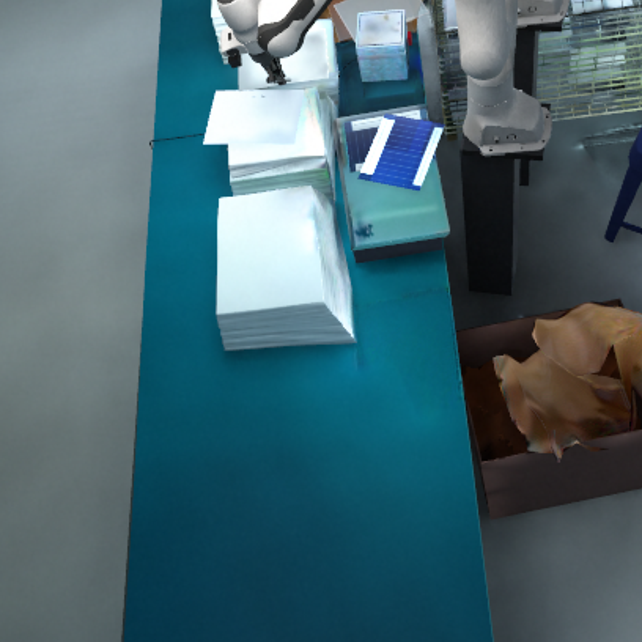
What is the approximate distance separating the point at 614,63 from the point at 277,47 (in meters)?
1.409

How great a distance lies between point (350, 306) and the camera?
2127mm

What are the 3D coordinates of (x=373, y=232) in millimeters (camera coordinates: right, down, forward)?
(125, -211, 2128)

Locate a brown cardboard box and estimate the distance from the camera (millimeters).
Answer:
(623, 461), 2292 millimeters

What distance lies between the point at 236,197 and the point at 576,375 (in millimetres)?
967

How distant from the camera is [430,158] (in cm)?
219.9

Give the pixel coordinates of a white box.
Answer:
[381, 62]

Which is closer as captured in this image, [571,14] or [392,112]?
[392,112]

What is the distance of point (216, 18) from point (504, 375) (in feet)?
4.063

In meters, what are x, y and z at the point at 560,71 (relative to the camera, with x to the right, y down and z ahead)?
(0.785, -0.816, 2.921)

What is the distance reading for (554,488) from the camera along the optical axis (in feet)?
7.875

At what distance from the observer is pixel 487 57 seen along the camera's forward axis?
193.6 centimetres

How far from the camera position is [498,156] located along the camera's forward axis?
2270 millimetres

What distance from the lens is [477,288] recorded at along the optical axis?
9.518 ft

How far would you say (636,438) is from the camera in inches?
84.77

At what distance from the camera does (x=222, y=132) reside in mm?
2283

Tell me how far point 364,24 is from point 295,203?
0.576 meters

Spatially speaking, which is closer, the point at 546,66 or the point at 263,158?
the point at 263,158

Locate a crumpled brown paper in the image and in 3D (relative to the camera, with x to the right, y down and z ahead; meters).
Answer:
(570, 340), at (0.639, 0.050, 2.272)

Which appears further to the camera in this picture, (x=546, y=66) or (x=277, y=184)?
(x=546, y=66)
